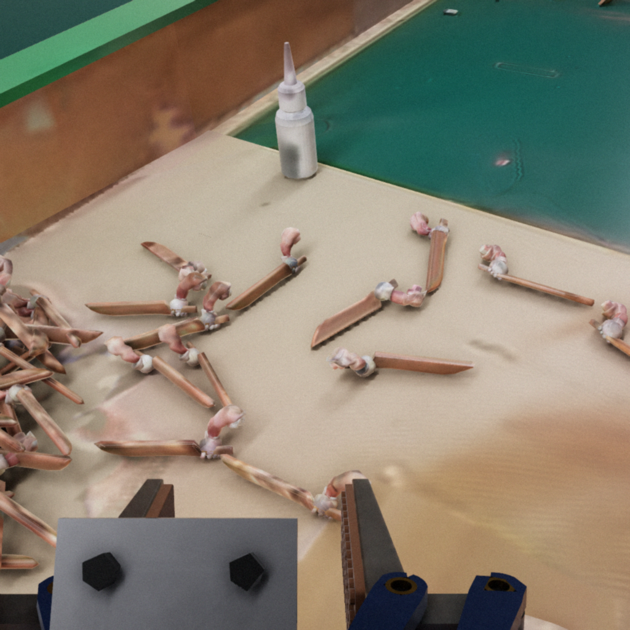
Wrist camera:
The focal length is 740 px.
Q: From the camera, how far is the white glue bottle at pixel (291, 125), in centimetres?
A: ~45.7 centimetres.
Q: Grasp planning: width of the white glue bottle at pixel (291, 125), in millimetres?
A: ~24 millimetres.
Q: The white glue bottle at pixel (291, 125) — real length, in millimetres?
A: ~58 millimetres.
